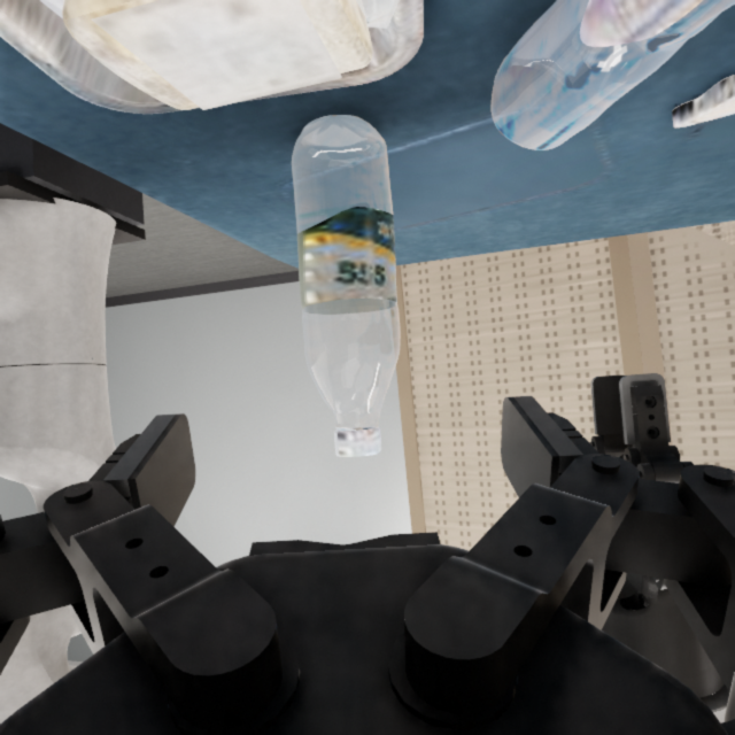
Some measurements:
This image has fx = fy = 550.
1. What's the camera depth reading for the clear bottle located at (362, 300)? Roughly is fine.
Somewhere near 14 in.
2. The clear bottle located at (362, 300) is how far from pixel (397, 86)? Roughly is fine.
Around 5 in.
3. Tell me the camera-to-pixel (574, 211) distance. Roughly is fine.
Looks like 25 in.
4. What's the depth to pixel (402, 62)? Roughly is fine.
Pixel (402, 62) sits about 11 in away.
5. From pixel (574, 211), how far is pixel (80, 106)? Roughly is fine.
Just about 20 in.
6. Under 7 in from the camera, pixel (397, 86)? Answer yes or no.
no
